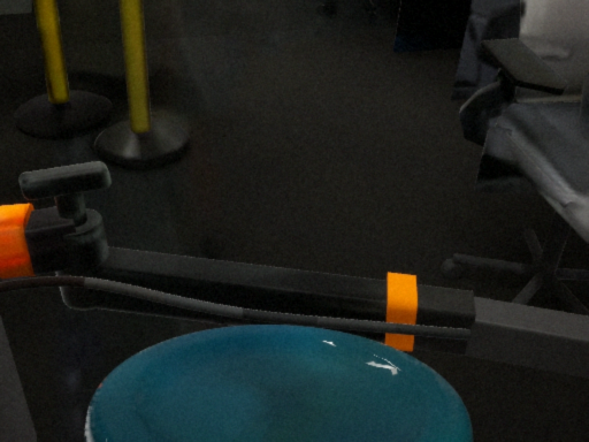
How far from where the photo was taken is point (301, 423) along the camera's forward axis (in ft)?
0.55

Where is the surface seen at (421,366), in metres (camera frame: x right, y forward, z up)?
(0.036, 0.196, -0.041)

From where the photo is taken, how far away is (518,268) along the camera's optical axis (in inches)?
73.75

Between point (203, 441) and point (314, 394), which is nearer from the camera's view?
point (203, 441)

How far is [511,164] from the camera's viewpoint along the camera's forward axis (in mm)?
1592

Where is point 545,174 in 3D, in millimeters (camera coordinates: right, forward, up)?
(550, 1533, 102)

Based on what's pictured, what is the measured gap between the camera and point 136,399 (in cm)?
17.1

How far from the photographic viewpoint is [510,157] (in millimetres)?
1593

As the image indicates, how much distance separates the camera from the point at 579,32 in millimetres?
1779

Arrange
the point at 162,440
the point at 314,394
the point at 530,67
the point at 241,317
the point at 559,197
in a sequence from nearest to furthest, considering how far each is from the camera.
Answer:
the point at 162,440 → the point at 314,394 → the point at 241,317 → the point at 559,197 → the point at 530,67

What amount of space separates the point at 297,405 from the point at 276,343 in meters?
0.04

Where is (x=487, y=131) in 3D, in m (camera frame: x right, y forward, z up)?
(0.458, 1.662, 0.212)

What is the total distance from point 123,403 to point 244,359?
0.141 ft

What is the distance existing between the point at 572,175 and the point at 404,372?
1.47 m

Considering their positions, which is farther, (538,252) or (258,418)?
(538,252)

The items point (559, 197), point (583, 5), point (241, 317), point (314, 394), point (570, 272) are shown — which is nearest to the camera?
point (314, 394)

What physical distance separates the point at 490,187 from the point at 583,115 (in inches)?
13.54

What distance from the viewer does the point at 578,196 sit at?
57.80 inches

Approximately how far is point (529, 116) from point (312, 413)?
1709 mm

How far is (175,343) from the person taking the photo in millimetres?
203

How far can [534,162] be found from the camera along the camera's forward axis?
1.57 metres

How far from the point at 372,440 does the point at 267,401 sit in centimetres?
3.0
